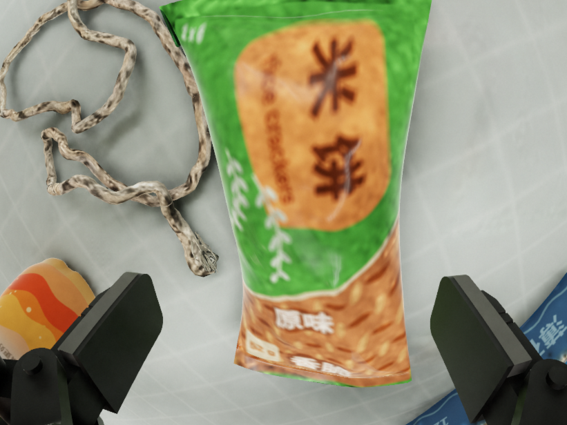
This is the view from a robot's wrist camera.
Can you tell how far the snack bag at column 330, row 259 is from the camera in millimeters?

98 millimeters

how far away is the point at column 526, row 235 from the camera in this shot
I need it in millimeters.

134 millimeters

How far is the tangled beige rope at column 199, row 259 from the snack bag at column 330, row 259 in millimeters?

79 millimeters

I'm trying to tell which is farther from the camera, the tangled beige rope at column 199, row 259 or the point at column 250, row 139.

the tangled beige rope at column 199, row 259

